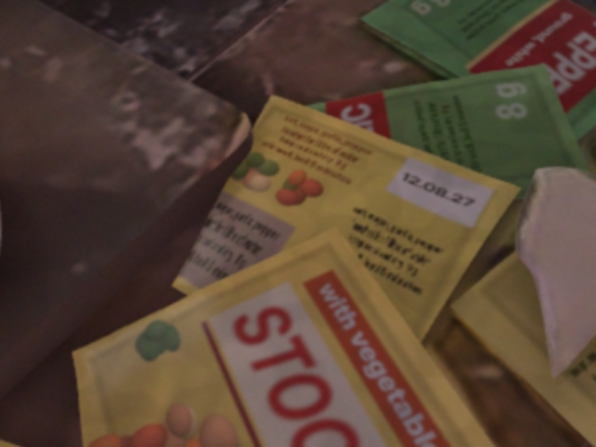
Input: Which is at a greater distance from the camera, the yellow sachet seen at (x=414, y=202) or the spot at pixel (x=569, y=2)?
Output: the spot at pixel (x=569, y=2)
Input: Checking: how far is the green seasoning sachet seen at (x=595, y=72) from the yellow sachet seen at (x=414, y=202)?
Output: 83 mm
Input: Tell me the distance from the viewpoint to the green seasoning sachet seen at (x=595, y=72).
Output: 190 mm
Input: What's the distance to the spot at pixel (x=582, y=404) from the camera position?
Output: 131 mm
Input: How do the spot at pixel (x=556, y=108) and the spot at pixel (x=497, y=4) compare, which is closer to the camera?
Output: the spot at pixel (x=556, y=108)
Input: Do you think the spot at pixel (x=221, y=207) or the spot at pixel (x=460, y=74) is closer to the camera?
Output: the spot at pixel (x=221, y=207)
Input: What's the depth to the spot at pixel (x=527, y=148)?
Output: 172 mm
